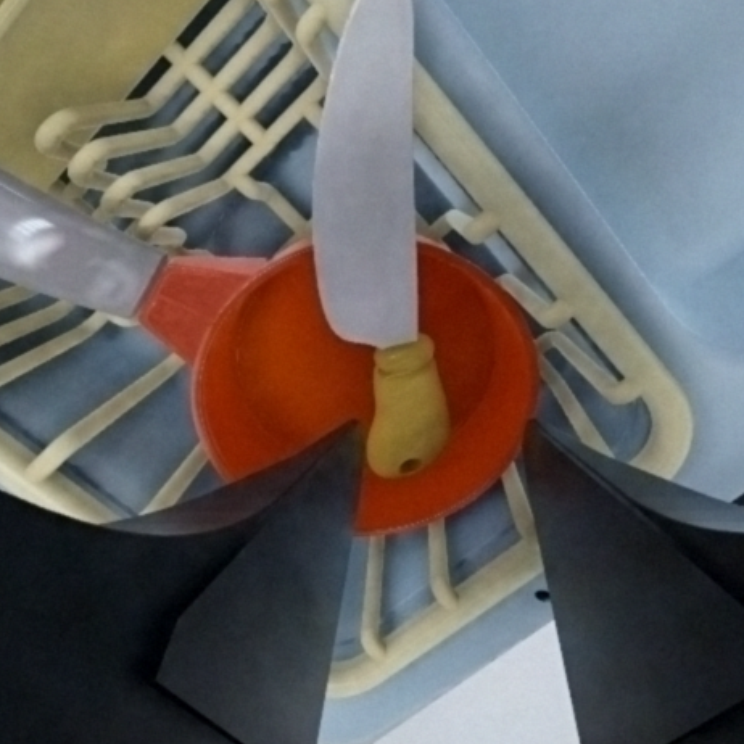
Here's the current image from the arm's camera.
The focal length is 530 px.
For the fingertips to be even with the point at (166, 29), the arm must advance two inches.
From the hand's current position, the toy knife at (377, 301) is to the left.
